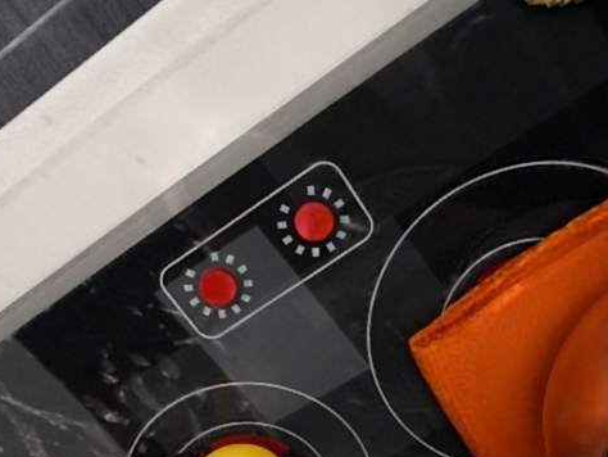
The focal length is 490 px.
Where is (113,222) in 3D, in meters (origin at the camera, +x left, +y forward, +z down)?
(0.061, 0.153, -0.002)

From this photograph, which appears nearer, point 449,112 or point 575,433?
point 575,433

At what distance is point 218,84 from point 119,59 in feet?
0.098

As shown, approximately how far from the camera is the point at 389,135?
0.493ft

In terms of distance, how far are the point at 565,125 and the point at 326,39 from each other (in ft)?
0.247

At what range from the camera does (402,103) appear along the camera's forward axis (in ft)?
0.489

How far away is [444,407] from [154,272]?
106mm

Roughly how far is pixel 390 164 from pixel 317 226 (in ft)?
0.095

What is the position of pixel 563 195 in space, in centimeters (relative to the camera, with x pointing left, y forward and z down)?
(-7.9, 15.7, -0.9)

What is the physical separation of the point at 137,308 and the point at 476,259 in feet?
0.361

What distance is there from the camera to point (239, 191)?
0.150m

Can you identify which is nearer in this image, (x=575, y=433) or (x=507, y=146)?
(x=575, y=433)

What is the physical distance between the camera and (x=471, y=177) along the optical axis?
0.506 feet

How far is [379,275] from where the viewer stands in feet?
0.517

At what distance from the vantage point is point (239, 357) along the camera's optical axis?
0.522ft

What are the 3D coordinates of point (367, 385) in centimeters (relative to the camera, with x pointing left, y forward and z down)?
(-2.1, 16.4, 5.4)

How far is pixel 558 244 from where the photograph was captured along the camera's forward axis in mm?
156

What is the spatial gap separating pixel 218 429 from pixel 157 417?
0.071 feet

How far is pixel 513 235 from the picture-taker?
0.158 meters

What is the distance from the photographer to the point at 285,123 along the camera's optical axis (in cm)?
14.7
